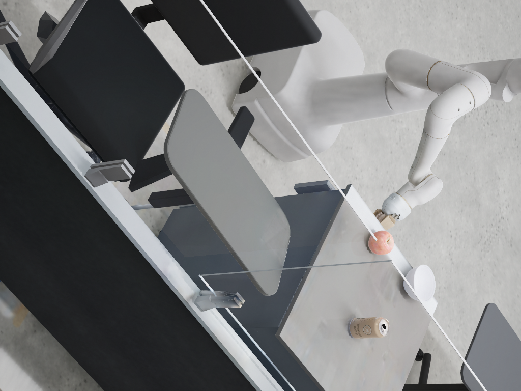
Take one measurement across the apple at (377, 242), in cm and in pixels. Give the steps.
True size ≈ 8.3 cm
Edge pixels: (368, 242), (393, 242)
Size in the image = 393 - 368 = 25 px
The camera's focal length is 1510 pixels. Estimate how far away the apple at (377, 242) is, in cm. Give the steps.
Depth = focal length * true size / size in the image = 1510 * 8.3 / 25 = 501.3 cm
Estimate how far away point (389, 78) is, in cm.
535.5
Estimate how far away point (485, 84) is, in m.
4.979
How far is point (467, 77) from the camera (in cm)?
500.0
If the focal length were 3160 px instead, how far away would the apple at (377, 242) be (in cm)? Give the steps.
Depth = focal length * true size / size in the image = 3160 * 8.3 / 25 = 1049.1 cm
